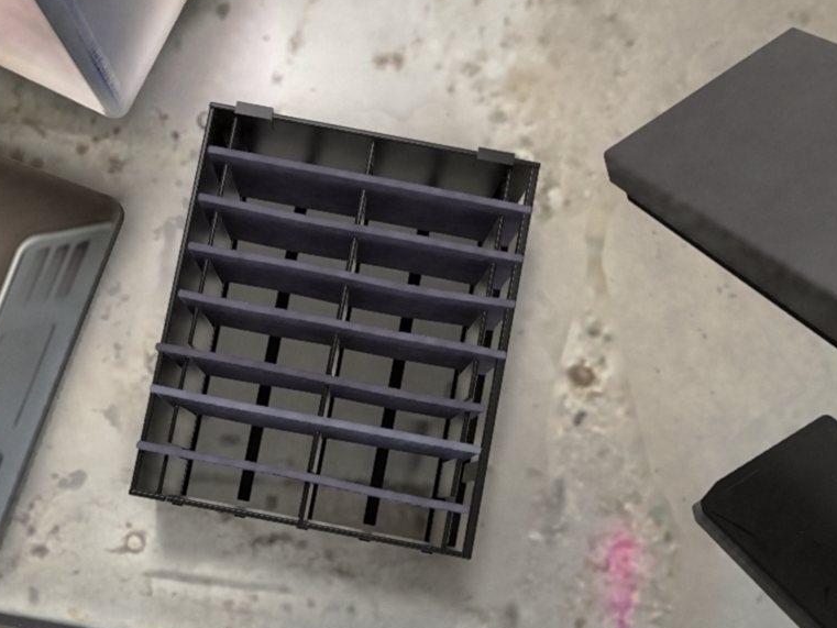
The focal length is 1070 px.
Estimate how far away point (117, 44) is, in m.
0.36
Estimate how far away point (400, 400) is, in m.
0.35
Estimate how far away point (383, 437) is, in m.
0.34
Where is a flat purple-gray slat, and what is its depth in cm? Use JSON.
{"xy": [270, 378], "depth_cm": 36.4}
